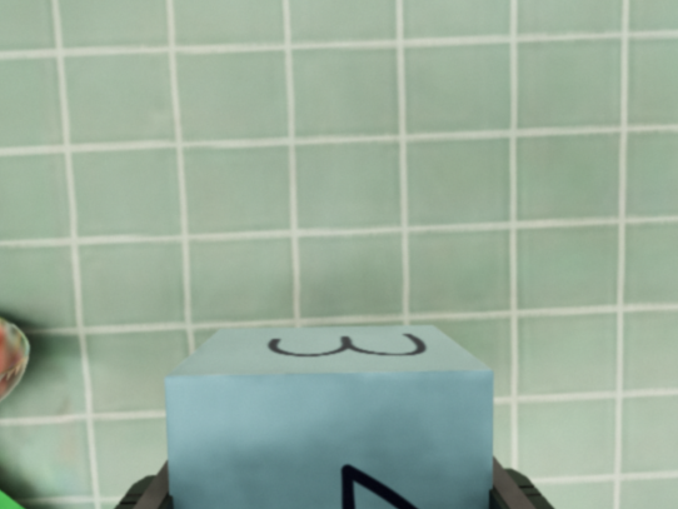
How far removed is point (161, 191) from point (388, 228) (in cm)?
9.8

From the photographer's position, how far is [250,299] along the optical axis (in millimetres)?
249

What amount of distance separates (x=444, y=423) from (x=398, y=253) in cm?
13.8

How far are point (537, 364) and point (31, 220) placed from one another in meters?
0.229

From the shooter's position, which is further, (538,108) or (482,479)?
(538,108)

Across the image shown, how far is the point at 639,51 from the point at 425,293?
5.35 inches

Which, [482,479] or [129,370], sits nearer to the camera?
[482,479]

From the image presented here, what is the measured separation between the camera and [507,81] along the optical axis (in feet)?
0.821

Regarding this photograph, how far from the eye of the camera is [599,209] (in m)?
0.253

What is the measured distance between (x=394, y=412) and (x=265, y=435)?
27mm

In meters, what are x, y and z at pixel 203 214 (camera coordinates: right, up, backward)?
(-0.058, 0.016, -0.248)

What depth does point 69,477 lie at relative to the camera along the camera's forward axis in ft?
0.817

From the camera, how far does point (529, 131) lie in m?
0.251

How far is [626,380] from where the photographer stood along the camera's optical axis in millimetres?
256

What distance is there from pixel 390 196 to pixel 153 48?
0.385 feet

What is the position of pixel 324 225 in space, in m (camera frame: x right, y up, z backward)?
(-0.006, 0.012, -0.250)

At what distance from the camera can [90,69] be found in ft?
0.803

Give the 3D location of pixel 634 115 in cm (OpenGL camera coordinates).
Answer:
(12.7, 5.9, -25.2)

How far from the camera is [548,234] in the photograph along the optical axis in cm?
25.3

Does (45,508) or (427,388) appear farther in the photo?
(45,508)

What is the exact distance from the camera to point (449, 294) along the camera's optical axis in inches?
9.92
